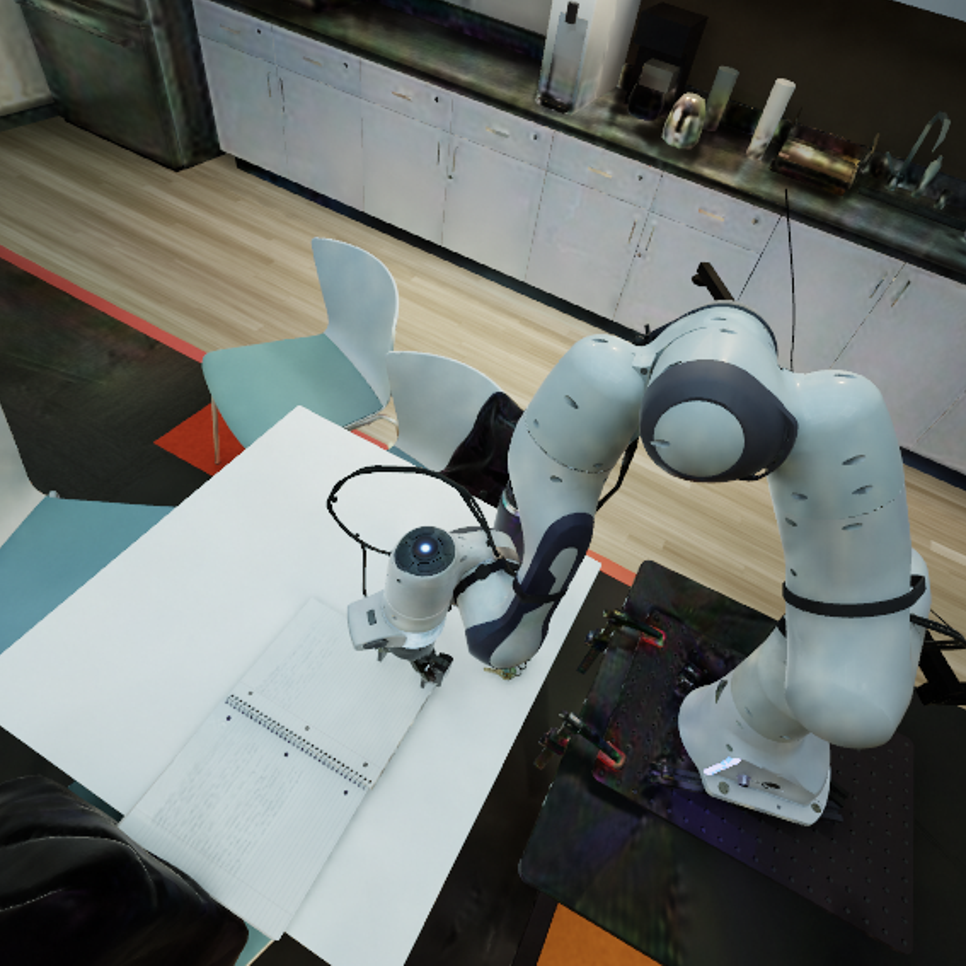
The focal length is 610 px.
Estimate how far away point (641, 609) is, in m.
1.06
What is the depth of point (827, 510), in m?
0.52
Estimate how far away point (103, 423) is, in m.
2.17
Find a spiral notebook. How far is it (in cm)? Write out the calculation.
Location: (258, 810)
Edge pixels: (213, 710), (354, 811)
Size in pixels = sqrt((354 - 213)^2 + (811 - 710)^2) = 173 px
Physical size: about 26.5 cm
Distance = focal length * physical size / size in pixels = 610 * 26.5 / 173 = 93.4 cm
